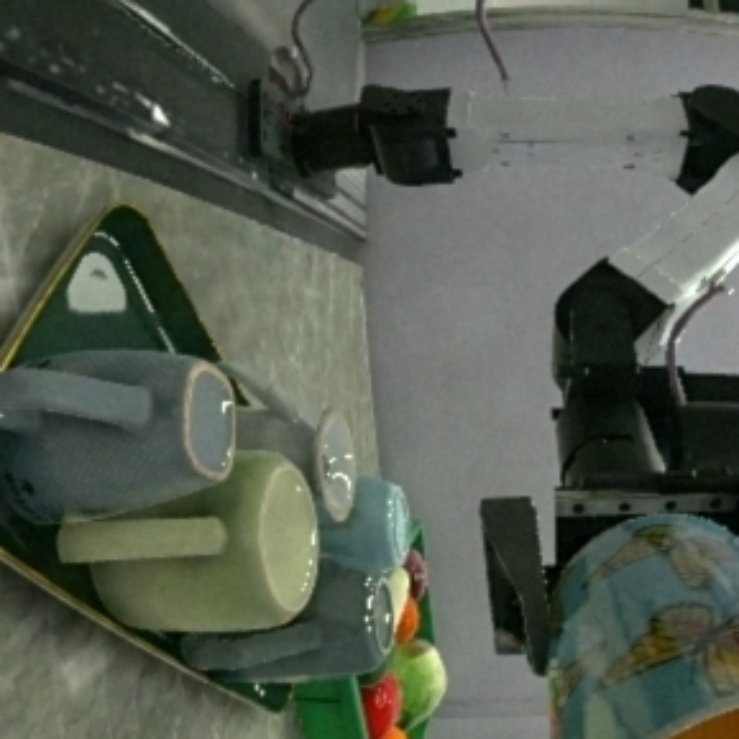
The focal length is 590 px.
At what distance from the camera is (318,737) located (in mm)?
434

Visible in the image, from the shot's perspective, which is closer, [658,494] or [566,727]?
[566,727]

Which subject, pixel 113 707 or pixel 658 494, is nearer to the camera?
pixel 658 494

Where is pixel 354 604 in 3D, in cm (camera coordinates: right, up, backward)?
(-1.2, -12.8, -31.0)

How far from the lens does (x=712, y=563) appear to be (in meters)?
0.133

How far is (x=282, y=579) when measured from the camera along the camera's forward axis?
259 mm

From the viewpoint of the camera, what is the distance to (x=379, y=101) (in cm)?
48.7

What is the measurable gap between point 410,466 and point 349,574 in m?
0.522

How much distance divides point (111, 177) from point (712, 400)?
364mm

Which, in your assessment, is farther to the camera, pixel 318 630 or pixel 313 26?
pixel 313 26

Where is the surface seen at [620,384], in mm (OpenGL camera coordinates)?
(147, -6, -330)

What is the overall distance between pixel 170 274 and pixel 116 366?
129 mm

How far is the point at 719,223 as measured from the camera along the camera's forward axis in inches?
14.23

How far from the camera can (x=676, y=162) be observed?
1.440 feet

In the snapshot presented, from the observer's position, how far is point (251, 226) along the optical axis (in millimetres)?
484

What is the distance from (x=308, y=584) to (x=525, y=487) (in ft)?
1.898

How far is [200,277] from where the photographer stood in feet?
1.316
